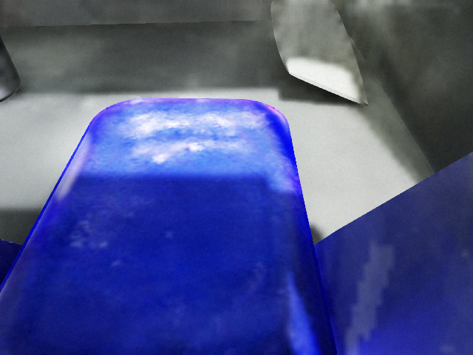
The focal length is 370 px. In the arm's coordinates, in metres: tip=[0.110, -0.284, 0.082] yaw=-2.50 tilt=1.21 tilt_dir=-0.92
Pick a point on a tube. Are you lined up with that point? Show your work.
Tube: at (309, 45)
Where the gripper would land, going straight down: (177, 305)
Offset right in the picture ~ 0.048 m
Offset up in the picture ~ 0.110 m
Picture right, in the arm's axes = (cos(yaw), sin(yaw)) = (cos(-2.50), sin(-2.50)) = (-0.801, -0.598)
Picture up, in the arm's axes = (-sin(yaw), cos(yaw)) = (0.598, -0.801)
Move = offset right * picture right + offset up * picture up = 0.048 * (-0.801, -0.598) + 0.110 * (0.598, -0.801) = (0.027, -0.117) m
New position = tip + move = (0.110, -0.284) + (0.027, -0.117) = (0.137, -0.401) m
Distance to move = sqrt(0.027**2 + (-0.117)**2) = 0.120 m
Lined up (within 0.02 m)? 0.120 >= 0.02, so no
